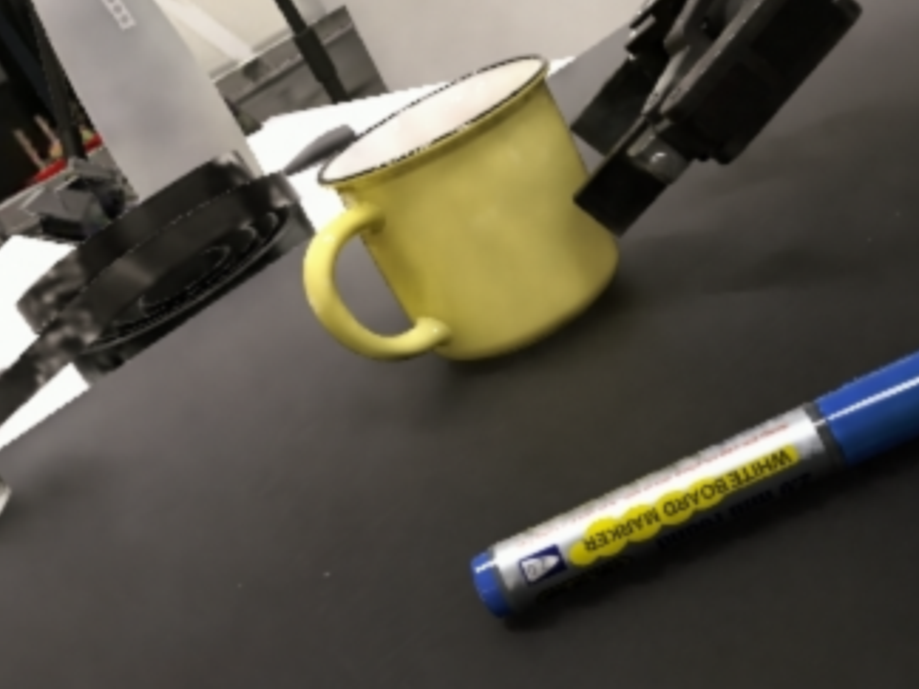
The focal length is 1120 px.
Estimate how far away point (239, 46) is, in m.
2.110
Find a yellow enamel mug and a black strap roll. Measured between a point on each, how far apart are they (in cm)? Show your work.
Yellow enamel mug: at (503, 216), depth ~ 38.9 cm
Black strap roll: at (126, 293), depth ~ 70.9 cm
Offset across the image ~ 23.5 cm
Depth offset = 70.9 - 38.9 = 32.0 cm
Total distance = sqrt(offset across the image**2 + depth offset**2) = sqrt(23.5**2 + 32.0**2) = 39.7 cm
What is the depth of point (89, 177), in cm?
116.3
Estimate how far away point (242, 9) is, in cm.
211.4
